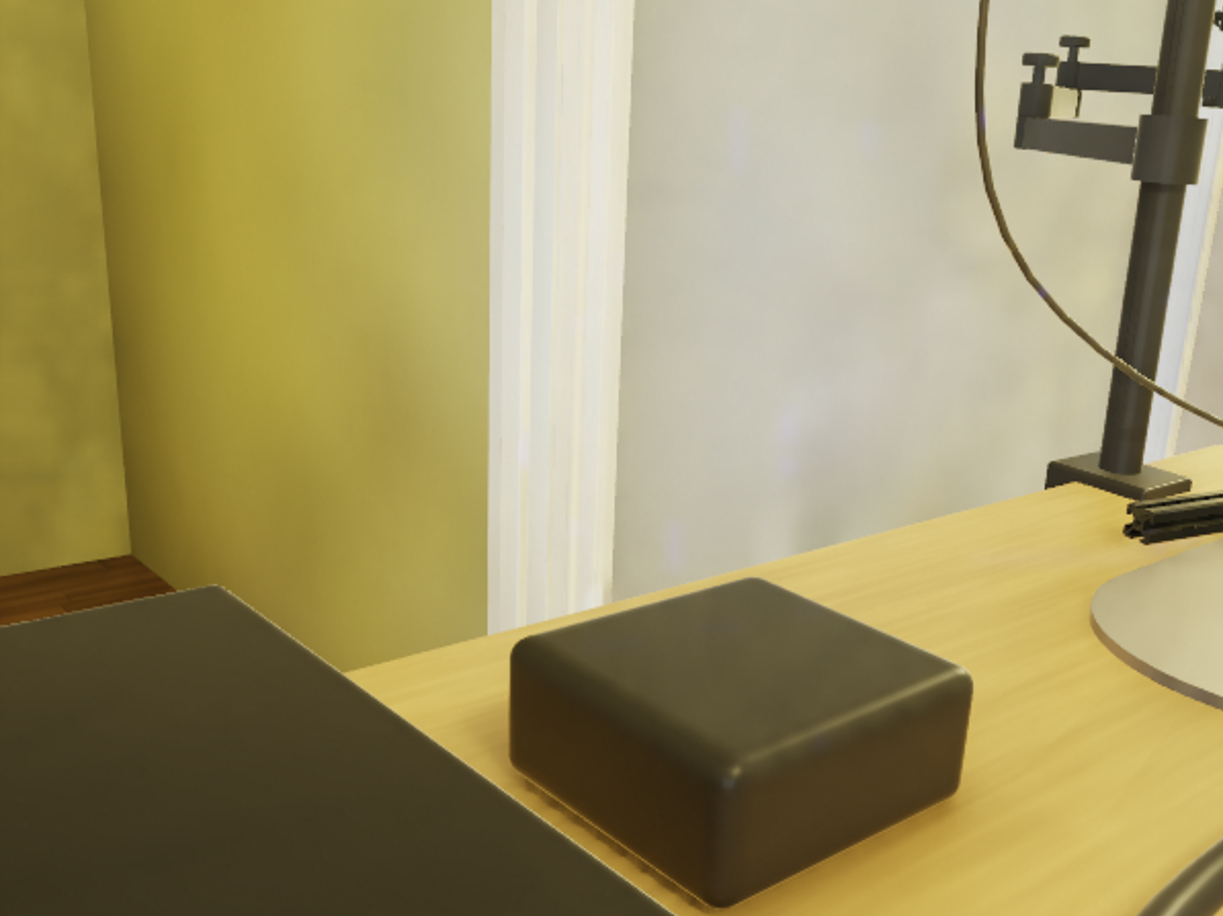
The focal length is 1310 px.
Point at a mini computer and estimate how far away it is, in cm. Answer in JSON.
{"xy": [742, 744], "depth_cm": 38.3}
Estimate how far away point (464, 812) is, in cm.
26.6
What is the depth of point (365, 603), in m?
2.007
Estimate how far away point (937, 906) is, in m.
0.404
